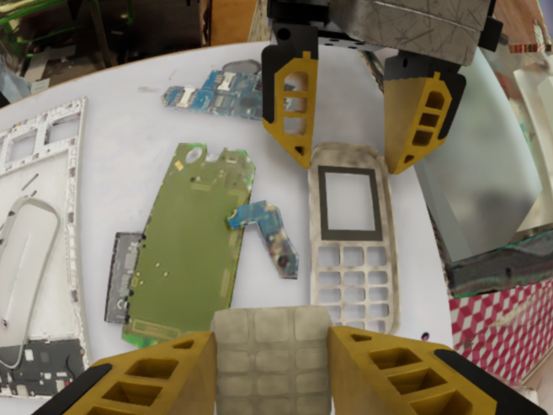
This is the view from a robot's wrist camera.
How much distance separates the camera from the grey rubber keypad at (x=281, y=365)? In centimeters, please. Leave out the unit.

9

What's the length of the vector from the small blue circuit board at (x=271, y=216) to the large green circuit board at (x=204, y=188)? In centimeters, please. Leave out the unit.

4

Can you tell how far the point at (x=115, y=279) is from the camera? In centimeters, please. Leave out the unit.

14

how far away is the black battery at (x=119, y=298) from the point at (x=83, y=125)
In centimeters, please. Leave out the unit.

13

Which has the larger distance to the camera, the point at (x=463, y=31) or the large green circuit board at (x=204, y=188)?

large green circuit board at (x=204, y=188)

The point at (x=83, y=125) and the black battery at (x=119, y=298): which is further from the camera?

point at (x=83, y=125)

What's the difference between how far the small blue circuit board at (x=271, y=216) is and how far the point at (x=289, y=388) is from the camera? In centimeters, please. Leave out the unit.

8

